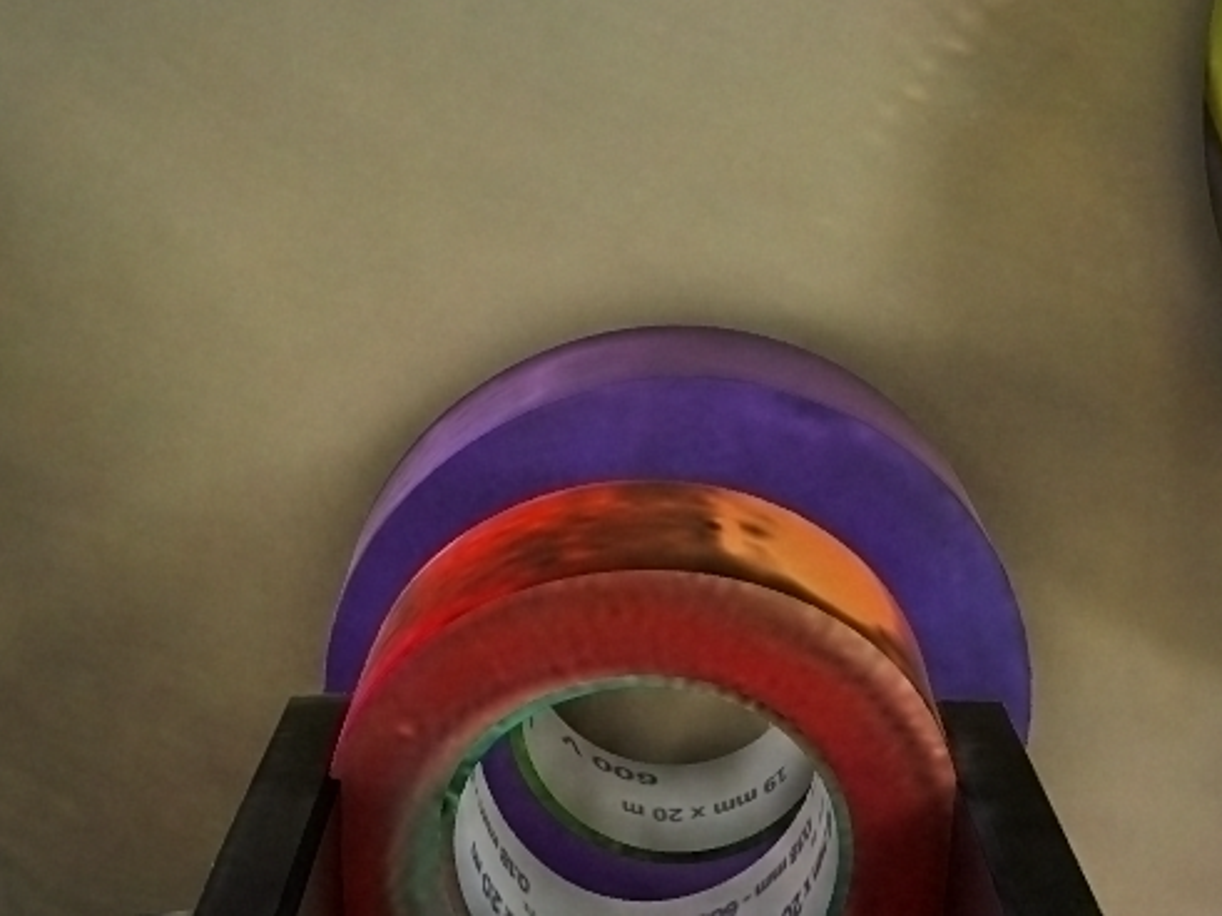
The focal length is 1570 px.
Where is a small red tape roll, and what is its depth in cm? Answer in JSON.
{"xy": [767, 643], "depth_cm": 11.4}
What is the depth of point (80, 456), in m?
0.174
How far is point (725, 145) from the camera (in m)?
0.162
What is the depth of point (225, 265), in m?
0.167
